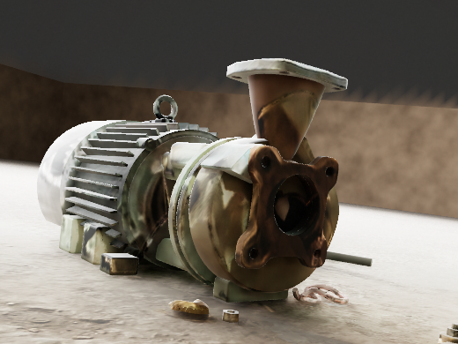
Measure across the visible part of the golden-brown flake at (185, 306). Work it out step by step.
Actual size ≈ 4.9 cm
Edge pixels: (169, 306), (207, 306)
Size in pixels = 207 − 169 = 38 px
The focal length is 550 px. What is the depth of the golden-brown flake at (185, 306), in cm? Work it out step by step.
Depth = focal length × actual size ÷ size in pixels = 550 × 4.9 ÷ 38 = 70.9 cm
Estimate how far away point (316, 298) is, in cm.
85.7
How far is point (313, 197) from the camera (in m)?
0.803
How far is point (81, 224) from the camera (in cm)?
101.0
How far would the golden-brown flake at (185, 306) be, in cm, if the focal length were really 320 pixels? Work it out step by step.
Depth = focal length × actual size ÷ size in pixels = 320 × 4.9 ÷ 38 = 41.3 cm
